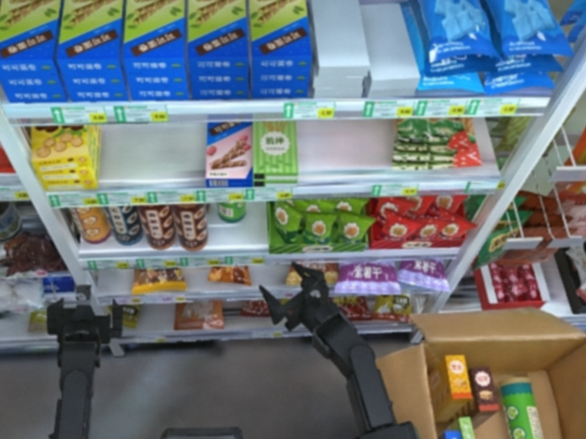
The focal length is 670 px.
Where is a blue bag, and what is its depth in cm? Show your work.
Location: (508, 4)
Opposite edges: (495, 23), (547, 3)
Size in pixels = √((547 − 495)² + (23 − 3)²) = 56 px
Actual size ≈ 8.7 cm
Distance = focal length × actual size / size in pixels = 670 × 8.7 / 56 = 104.1 cm
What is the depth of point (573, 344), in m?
1.436
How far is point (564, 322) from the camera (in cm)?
144.3
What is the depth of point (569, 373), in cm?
147.2
